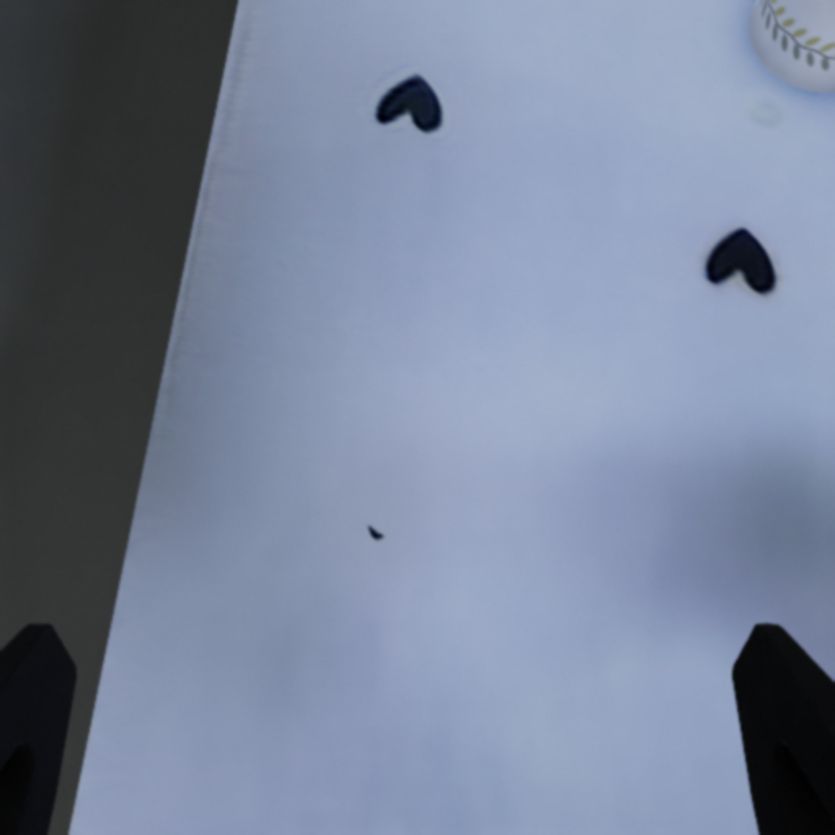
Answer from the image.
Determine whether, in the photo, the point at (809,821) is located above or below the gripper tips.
below
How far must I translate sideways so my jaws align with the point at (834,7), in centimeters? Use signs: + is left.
-16.7
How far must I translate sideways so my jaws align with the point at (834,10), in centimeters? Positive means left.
-16.7
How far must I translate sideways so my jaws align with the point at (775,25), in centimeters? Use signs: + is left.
-15.6
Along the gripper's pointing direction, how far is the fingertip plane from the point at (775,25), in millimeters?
302
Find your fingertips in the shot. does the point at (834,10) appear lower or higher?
higher
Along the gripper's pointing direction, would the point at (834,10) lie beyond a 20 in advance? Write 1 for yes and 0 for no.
0
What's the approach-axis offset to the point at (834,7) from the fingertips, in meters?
0.278
